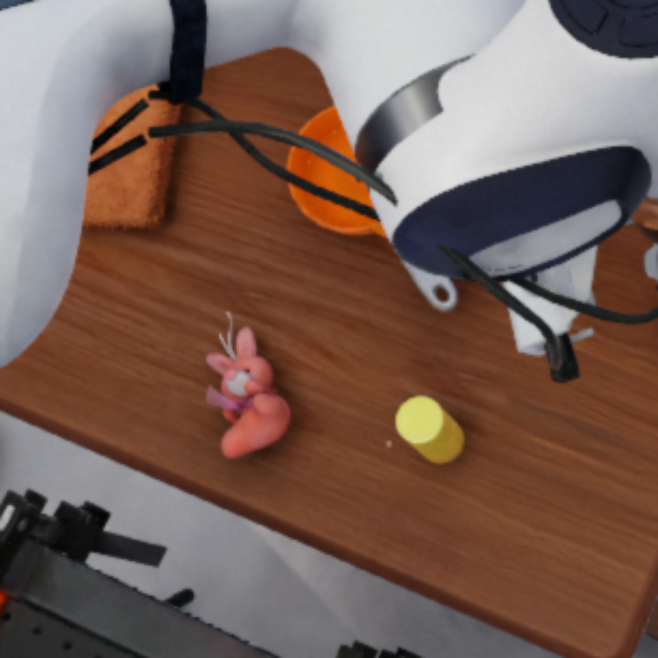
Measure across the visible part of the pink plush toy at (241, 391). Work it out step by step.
True size ~ 4.4 cm
Endpoints: (208, 404), (272, 380)
Size in the image = sqrt((272 - 208)**2 + (404 - 380)**2) = 68 px
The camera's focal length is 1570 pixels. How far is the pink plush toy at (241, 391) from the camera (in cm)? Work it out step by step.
Depth = focal length * true size / size in the image = 1570 * 4.4 / 68 = 101.6 cm
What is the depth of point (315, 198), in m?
1.064
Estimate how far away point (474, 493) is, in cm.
99.0
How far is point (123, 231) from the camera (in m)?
1.099
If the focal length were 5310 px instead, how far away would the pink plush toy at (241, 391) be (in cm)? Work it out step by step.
Depth = focal length * true size / size in the image = 5310 * 4.4 / 68 = 343.6 cm
